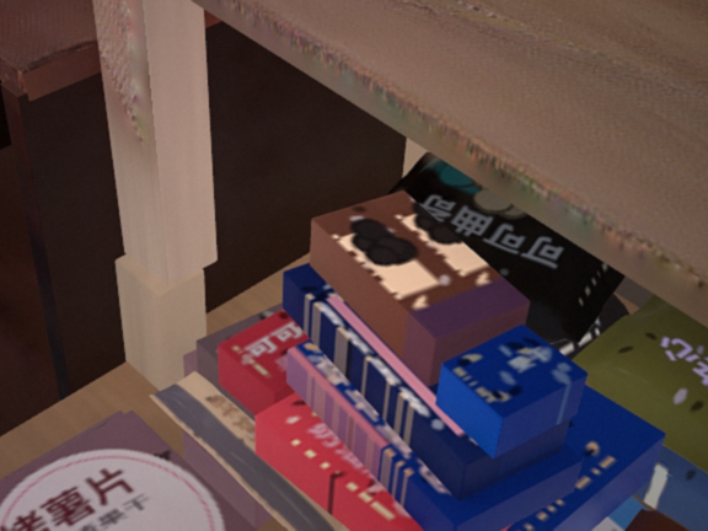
Q: hey which is further back, the red snack carton at (307, 455) or the small blue carton at (484, 386)
A: red snack carton
Q: What's the z-distance of point (331, 295) from the camera, in centimetres?
A: 56.2
Q: How far is the long blue carton at (409, 494) from where the picture was taken, in centimetres?
A: 50.9
